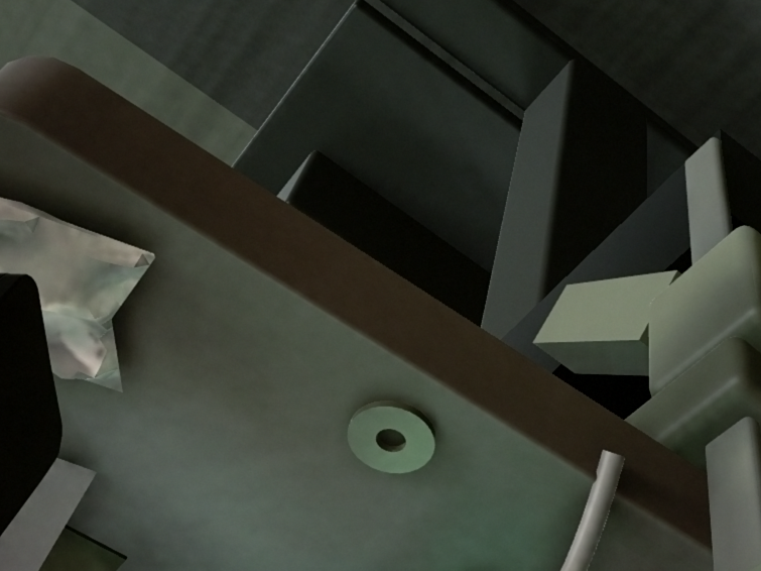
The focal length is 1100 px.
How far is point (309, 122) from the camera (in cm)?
101.2
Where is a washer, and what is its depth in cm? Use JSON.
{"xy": [391, 459], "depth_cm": 25.1}
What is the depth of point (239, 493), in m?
0.266
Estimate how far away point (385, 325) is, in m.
0.242
